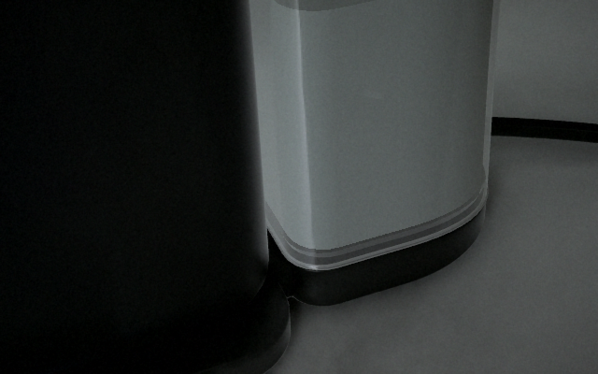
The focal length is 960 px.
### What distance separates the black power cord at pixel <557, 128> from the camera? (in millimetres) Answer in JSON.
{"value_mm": 349}

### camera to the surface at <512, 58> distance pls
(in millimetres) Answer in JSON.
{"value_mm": 422}

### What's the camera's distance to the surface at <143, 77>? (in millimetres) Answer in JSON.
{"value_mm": 221}

